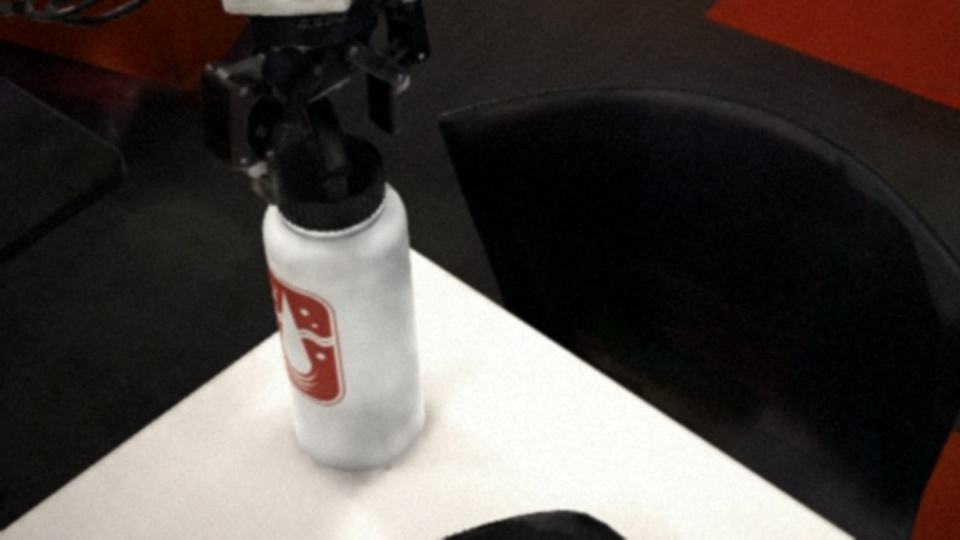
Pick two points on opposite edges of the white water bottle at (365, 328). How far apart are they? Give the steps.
Actual size ≈ 8.8 cm
Edge pixels: (282, 343), (416, 320)
Apparent size = √((416 − 282)² + (343 − 320)²) = 136 px
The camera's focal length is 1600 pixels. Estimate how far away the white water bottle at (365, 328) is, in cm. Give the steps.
Depth = focal length × actual size / apparent size = 1600 × 8.8 / 136 = 103.5 cm
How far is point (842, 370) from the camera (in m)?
1.33
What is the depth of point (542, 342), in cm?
119.3
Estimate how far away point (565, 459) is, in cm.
110.9
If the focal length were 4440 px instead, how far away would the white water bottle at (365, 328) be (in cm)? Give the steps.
Depth = focal length × actual size / apparent size = 4440 × 8.8 / 136 = 287.3 cm
